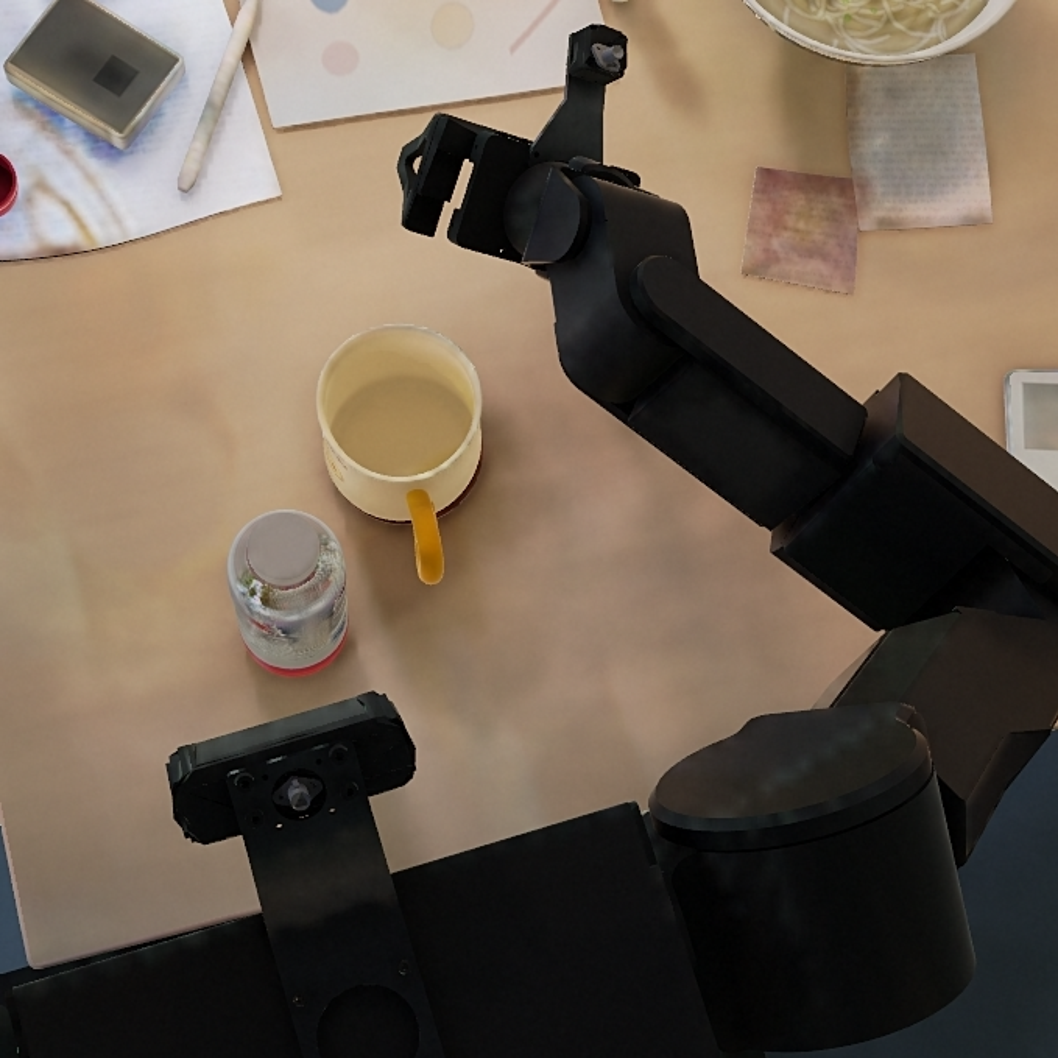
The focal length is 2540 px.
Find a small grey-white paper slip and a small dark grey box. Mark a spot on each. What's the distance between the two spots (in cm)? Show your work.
Small grey-white paper slip: at (937, 102), depth ≈ 162.7 cm
Small dark grey box: at (106, 95), depth ≈ 155.9 cm
Difference across the image ≈ 52.0 cm
Depth difference = 162.7 - 155.9 = 6.8 cm
Total distance = √(difference across the image² + depth difference²) = √(52.0² + 6.8²) = 52.4 cm
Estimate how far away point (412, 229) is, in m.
1.422
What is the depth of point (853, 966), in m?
1.024
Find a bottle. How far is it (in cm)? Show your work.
Position in the image: (270, 603)
Edge pixels: (232, 597), (347, 588)
Apparent span = √((347 - 232)² + (597 - 588)²) = 115 px
Real span ≈ 6.4 cm
Distance = focal length · real span / apparent span = 2540 · 6.4 / 115 = 141.4 cm
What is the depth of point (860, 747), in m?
1.062
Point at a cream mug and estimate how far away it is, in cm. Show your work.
Position in the image: (390, 384)
Edge pixels: (324, 454), (479, 454)
Apparent span = 479 - 324 = 155 px
Real span ≈ 9.1 cm
Distance = focal length · real span / apparent span = 2540 · 9.1 / 155 = 149.1 cm
